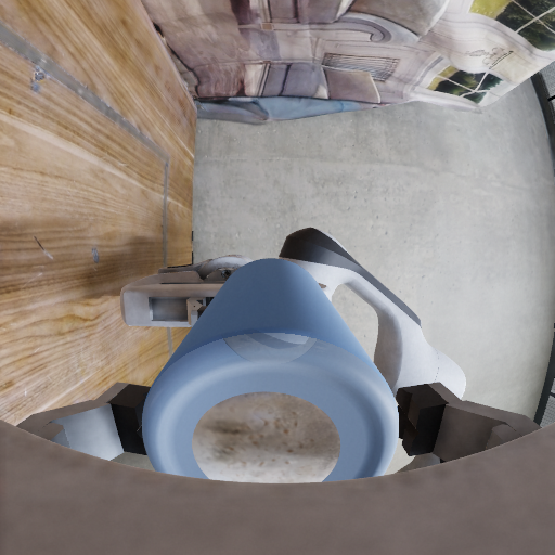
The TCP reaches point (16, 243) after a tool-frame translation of 24.7 cm left, 6.5 cm up and 10.7 cm forward.
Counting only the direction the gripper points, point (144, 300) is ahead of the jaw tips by 15.4 cm.
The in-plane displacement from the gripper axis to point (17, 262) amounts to 24.6 cm left and 4.7 cm up.
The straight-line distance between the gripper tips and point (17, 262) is 27.3 cm.
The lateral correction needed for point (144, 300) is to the left.
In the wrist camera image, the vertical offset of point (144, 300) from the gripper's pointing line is 0.8 cm up.
